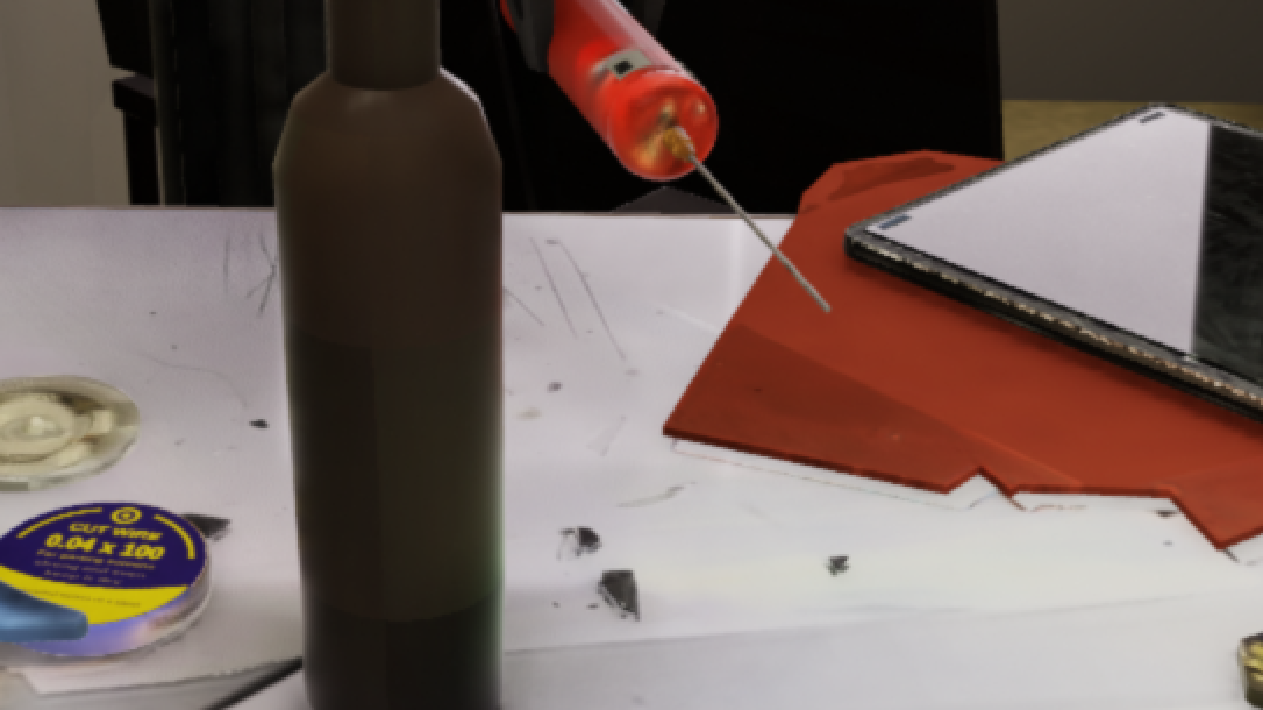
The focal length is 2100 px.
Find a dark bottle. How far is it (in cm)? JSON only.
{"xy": [387, 494], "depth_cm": 38.8}
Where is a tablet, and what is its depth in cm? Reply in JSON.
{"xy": [1112, 278], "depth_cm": 58.5}
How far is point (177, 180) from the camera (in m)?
0.969
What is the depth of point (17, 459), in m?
0.512
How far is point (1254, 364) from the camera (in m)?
0.537
